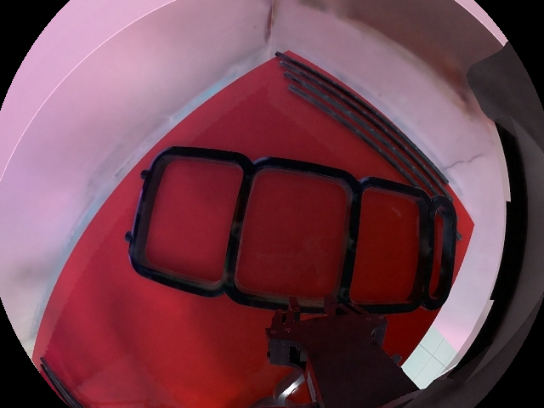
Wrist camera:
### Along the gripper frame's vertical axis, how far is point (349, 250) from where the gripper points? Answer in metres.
Up by 0.048 metres

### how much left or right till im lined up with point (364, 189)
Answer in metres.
Right by 0.082 metres

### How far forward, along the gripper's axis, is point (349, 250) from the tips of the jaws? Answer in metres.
About 0.038 metres

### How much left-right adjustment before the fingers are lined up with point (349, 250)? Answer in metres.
Right by 0.055 metres

